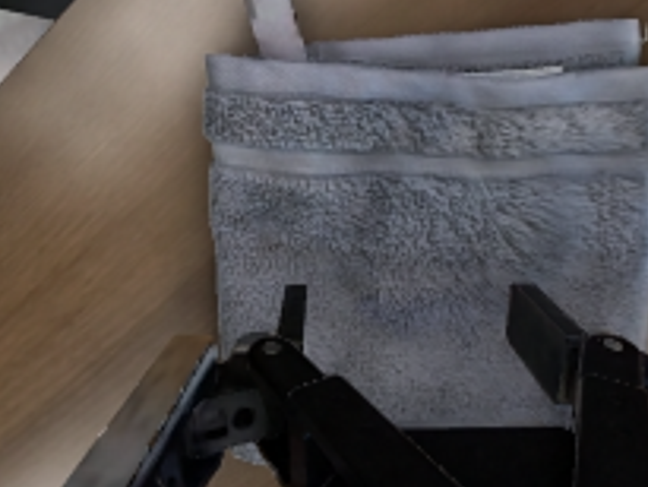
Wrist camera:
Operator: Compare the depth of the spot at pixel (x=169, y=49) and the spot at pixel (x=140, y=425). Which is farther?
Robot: The spot at pixel (x=169, y=49) is the more distant one.
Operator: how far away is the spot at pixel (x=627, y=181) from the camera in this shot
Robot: Close to 17.3 centimeters.
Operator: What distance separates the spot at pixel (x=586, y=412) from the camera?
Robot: About 9.0 centimeters from the camera.
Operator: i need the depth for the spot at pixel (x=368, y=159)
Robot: 16.8 centimeters.
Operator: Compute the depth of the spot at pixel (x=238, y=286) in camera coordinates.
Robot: 18.7 centimeters or so.
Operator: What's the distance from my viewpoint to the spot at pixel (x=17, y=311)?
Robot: Somewhere near 21.5 centimeters.
